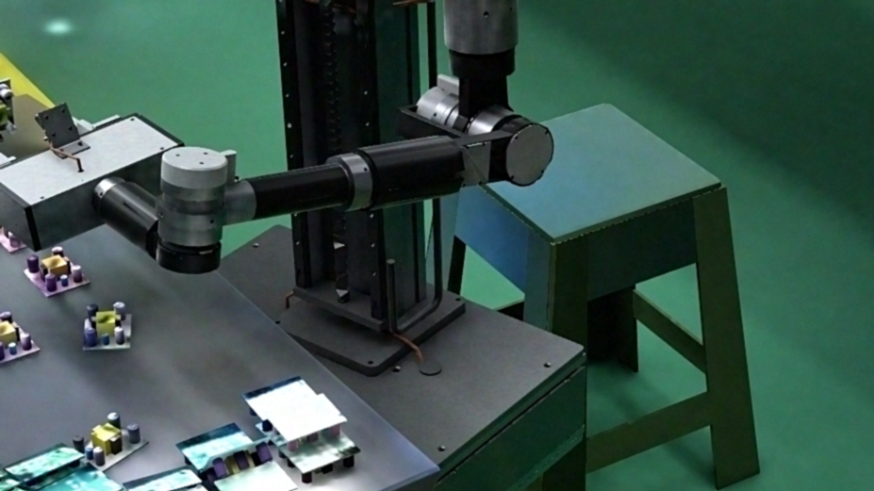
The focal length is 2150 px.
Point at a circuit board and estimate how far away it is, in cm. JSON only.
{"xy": [239, 463], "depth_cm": 166.6}
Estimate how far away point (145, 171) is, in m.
1.820
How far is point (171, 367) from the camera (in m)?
1.818
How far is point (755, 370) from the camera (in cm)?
323.6
